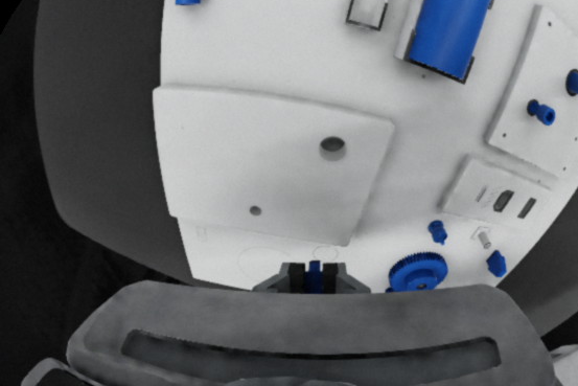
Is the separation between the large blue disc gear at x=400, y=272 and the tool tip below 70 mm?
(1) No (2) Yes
(1)
